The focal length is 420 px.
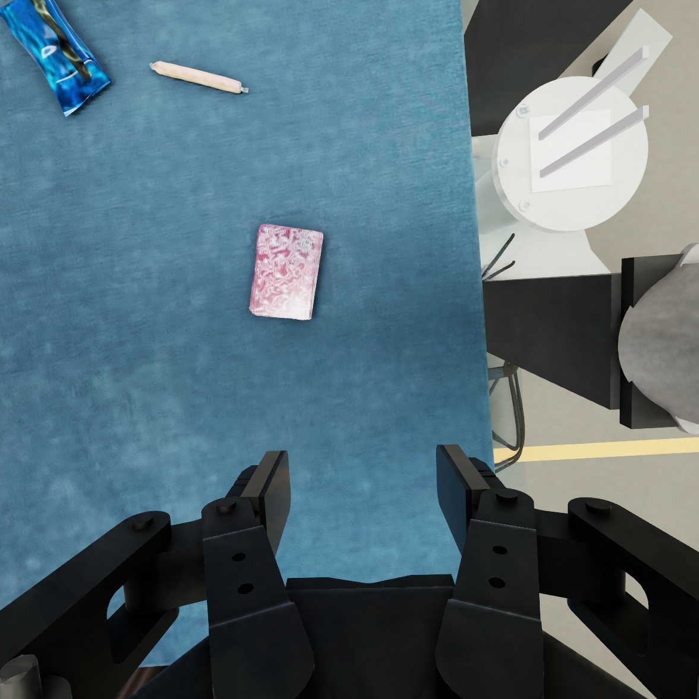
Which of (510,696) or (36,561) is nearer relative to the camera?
(510,696)

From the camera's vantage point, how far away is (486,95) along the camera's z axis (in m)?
0.822

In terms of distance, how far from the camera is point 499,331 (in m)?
0.769

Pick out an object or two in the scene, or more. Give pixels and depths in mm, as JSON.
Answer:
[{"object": "small pink stick", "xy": [222, 82], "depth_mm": 393}]

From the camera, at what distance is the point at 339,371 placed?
44.3cm

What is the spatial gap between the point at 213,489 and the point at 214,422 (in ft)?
0.250

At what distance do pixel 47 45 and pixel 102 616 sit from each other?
1.612ft

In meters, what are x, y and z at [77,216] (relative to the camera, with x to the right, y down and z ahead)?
(-0.279, -0.136, 0.422)

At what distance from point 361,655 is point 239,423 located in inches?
16.13

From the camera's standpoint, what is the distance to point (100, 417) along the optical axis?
1.483 feet

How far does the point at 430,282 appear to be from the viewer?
430 mm

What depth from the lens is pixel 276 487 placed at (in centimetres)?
12.8

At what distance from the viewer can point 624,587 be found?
0.095 meters

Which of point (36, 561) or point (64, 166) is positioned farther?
point (36, 561)

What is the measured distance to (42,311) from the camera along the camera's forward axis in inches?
17.15

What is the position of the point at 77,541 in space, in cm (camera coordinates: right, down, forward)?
(-30.9, 21.7, 47.3)

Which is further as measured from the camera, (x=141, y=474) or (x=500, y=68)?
(x=500, y=68)

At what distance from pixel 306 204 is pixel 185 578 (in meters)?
0.378
